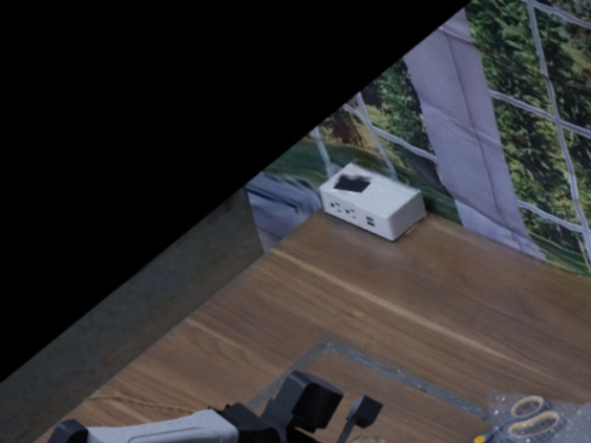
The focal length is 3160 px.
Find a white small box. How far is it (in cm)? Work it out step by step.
Pixel: (350, 189)
Edge pixels: (360, 228), (383, 175)
Size in the image = √((383 − 360)² + (228 − 175)²) = 58 px
Physical size ≈ 8.3 cm
Distance = focal length × physical size ÷ size in the image = 3160 × 8.3 ÷ 58 = 452.2 cm
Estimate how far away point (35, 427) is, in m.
5.639
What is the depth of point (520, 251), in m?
4.331
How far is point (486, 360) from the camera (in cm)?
416.9
